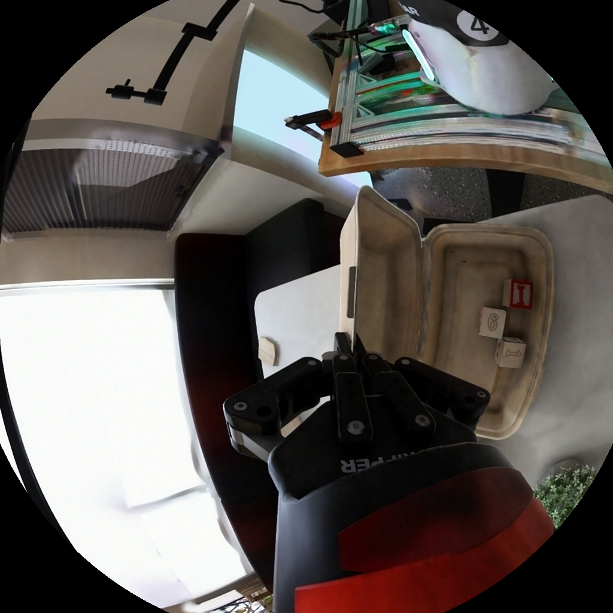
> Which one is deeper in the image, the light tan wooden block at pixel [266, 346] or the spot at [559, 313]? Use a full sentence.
Of the spot at [559, 313] and the light tan wooden block at pixel [266, 346], the more remote from the camera is the light tan wooden block at pixel [266, 346].
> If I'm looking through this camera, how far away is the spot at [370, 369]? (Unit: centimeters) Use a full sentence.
The spot at [370, 369] is at a depth of 11.4 cm.
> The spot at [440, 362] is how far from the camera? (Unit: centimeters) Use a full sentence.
In this image, the depth of the spot at [440, 362] is roughly 26.7 cm.
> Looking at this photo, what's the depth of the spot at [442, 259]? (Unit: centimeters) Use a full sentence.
From where the picture was taken, the spot at [442, 259] is about 25.3 cm away.
